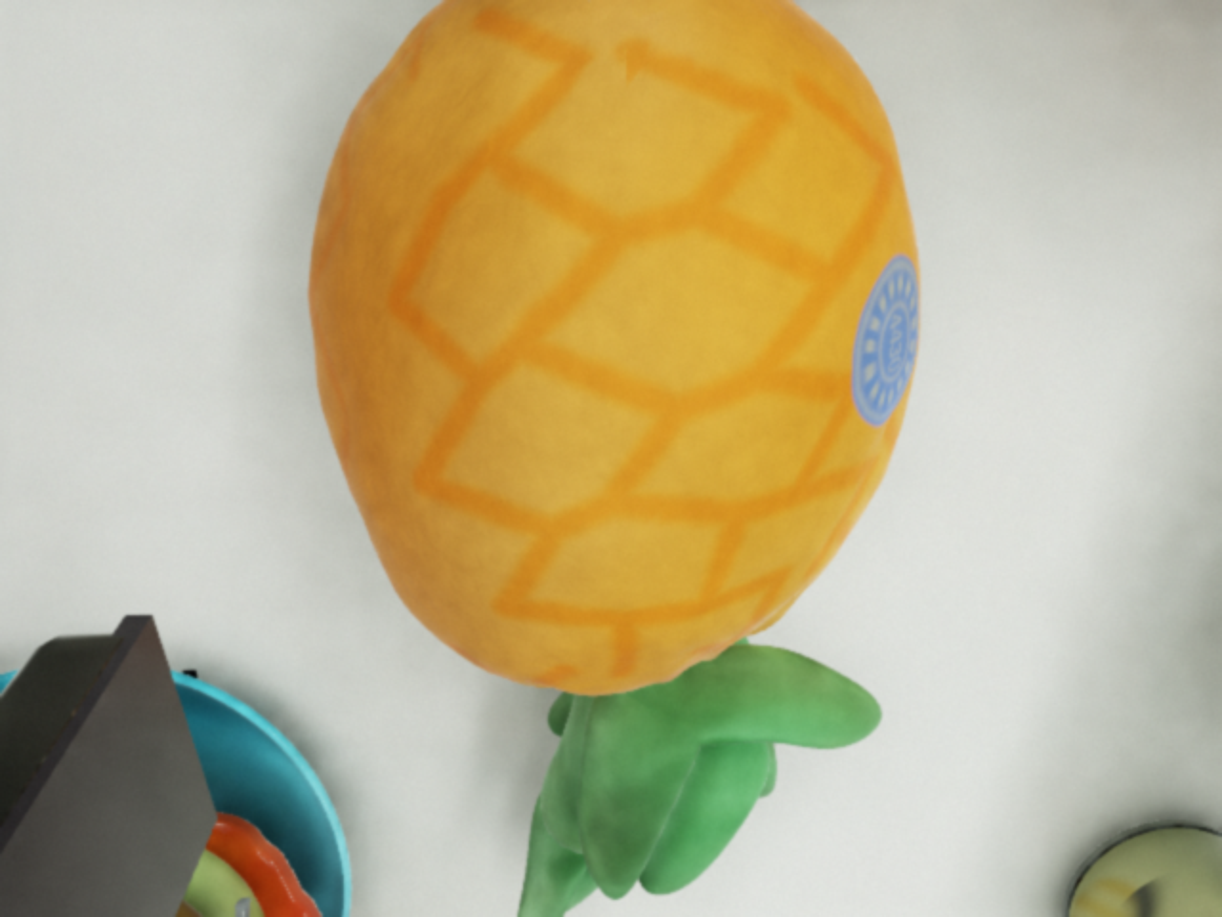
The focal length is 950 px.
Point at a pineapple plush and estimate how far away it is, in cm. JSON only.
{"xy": [629, 434], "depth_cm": 10.0}
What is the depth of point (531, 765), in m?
0.206
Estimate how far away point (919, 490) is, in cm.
19.2
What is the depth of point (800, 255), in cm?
10.2
